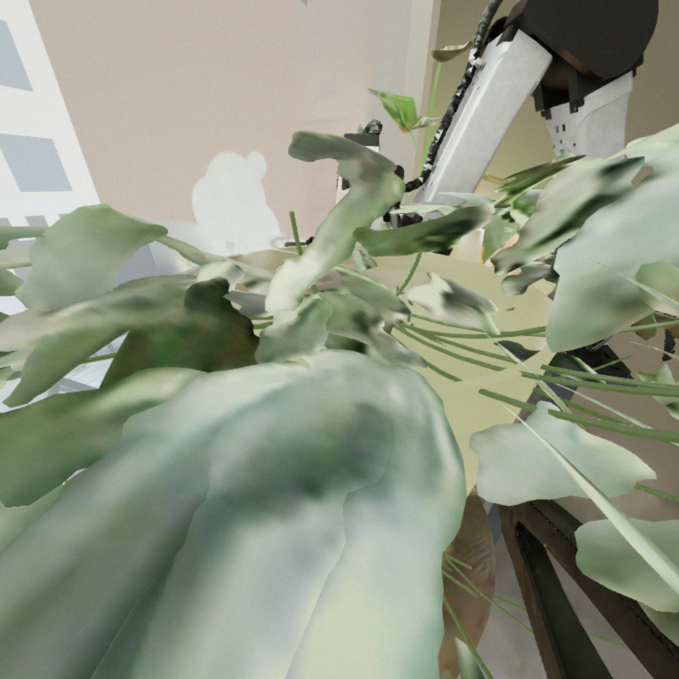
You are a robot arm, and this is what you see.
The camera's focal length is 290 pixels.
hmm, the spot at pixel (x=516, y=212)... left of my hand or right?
I'm going with right.
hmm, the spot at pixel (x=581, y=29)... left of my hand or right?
I'm going with right.
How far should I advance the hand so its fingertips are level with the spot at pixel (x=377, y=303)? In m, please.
0.011 m along the approach axis.
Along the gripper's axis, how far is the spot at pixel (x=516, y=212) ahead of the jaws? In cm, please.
About 4.5 cm along the axis.
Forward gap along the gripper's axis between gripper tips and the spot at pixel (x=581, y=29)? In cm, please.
28.8 cm along the approach axis.
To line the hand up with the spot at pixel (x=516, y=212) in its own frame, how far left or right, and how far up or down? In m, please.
It's 0.053 m to the right and 0.077 m up.
